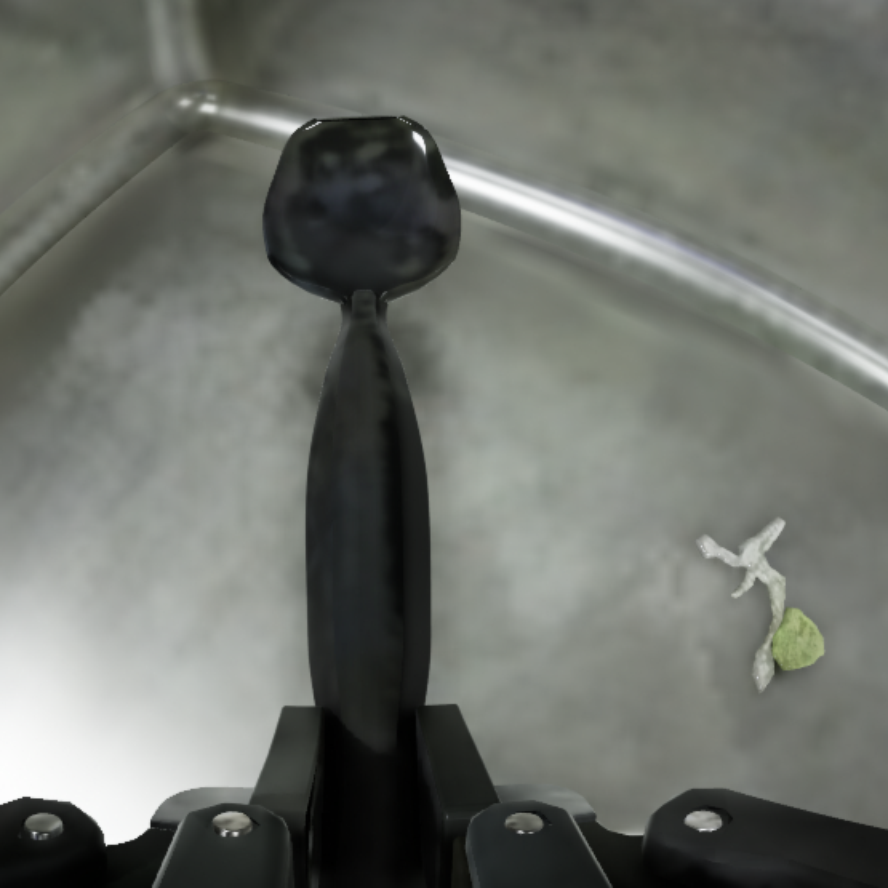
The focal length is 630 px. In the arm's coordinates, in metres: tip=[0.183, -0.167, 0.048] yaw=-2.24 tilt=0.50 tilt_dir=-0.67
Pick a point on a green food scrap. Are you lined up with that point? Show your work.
Green food scrap: pixel (802, 632)
Where the gripper would land: (365, 767)
Error right in the image ≈ 0.132 m
Error up in the image ≈ 0.024 m
Image right, in the arm's axes = (cos(yaw), sin(yaw)) = (cos(-2.24), sin(-2.24)) = (-0.620, -0.784)
Image up, in the arm's axes = (-sin(yaw), cos(yaw)) = (0.784, -0.620)
Move = error right × image right + error up × image up = 0.132 × (-0.620, -0.784) + 0.024 × (0.784, -0.620) = (-0.063, -0.118) m
Goal = tip + move = (0.183, -0.167) + (-0.063, -0.118) = (0.120, -0.285) m
Distance to move = √((-0.063)² + (-0.118)²) = 0.134 m
Lined up (within 0.02 m)? 0.134 ≥ 0.02, so no
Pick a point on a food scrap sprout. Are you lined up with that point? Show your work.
Food scrap sprout: pixel (762, 540)
Where the gripper would land: (365, 767)
Error right in the image ≈ 0.125 m
Error up in the image ≈ 0.055 m
Image right, in the arm's axes = (cos(yaw), sin(yaw)) = (cos(-2.24), sin(-2.24)) = (-0.620, -0.784)
Image up, in the arm's axes = (-sin(yaw), cos(yaw)) = (0.784, -0.620)
Move = error right × image right + error up × image up = 0.125 × (-0.620, -0.784) + 0.055 × (0.784, -0.620) = (-0.034, -0.132) m
Goal = tip + move = (0.183, -0.167) + (-0.034, -0.132) = (0.149, -0.299) m
Distance to move = √((-0.034)² + (-0.132)²) = 0.136 m
Lined up (within 0.02 m)? 0.136 ≥ 0.02, so no
